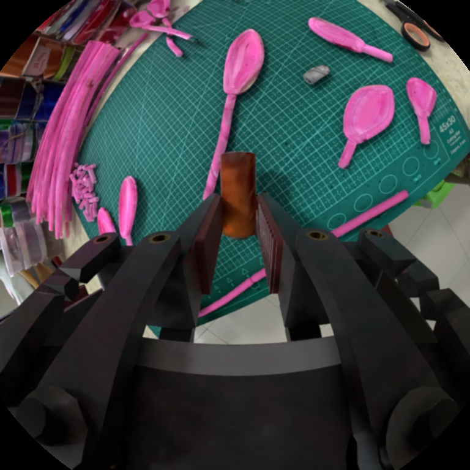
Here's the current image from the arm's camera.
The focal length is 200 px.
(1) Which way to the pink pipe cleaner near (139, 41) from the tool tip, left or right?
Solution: left
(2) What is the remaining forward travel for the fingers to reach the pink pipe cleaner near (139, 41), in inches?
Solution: ~3.8 in
